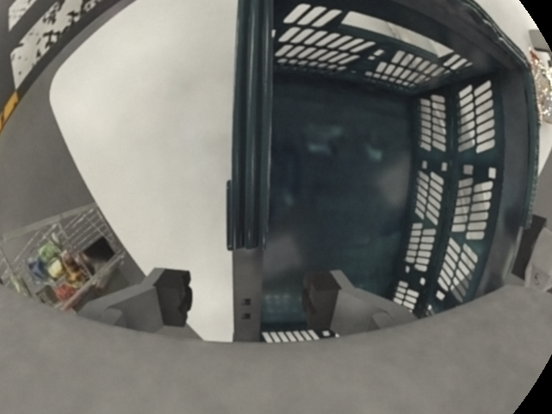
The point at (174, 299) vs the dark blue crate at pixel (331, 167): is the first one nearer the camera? yes
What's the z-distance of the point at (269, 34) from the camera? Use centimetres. about 5.5 centimetres
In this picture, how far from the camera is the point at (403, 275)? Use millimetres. about 243 millimetres
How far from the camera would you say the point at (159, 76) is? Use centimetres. about 19.1 centimetres
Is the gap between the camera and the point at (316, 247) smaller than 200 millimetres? no
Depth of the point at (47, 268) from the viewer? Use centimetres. about 49.6 centimetres
